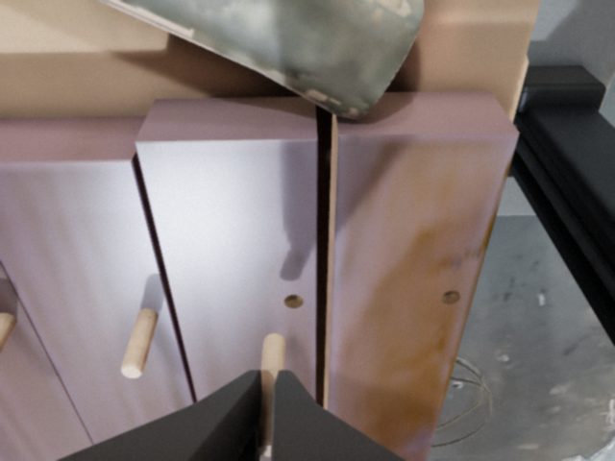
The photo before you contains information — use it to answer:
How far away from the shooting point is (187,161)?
11.6 cm

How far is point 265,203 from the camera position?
12.4 centimetres

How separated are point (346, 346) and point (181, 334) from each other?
0.05 m

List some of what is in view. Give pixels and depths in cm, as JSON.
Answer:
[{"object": "brown slat", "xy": [424, 223], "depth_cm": 12.8}]

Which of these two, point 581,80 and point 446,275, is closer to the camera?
point 446,275

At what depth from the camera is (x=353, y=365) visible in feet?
0.54

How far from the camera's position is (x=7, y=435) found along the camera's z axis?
185 millimetres

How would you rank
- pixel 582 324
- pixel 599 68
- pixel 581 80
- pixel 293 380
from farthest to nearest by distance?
1. pixel 582 324
2. pixel 599 68
3. pixel 581 80
4. pixel 293 380

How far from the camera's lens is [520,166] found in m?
0.78

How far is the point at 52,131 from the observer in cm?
12.7

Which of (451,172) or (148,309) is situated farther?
(148,309)

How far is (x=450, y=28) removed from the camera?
12.1 cm

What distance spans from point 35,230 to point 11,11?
5.0cm

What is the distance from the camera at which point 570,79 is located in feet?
2.53

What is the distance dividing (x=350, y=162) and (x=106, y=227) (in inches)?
2.42

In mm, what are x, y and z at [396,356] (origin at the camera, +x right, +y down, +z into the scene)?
(27, 39, 161)

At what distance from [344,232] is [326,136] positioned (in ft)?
0.09

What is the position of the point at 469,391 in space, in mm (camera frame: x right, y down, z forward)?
(530, 527, 1703)
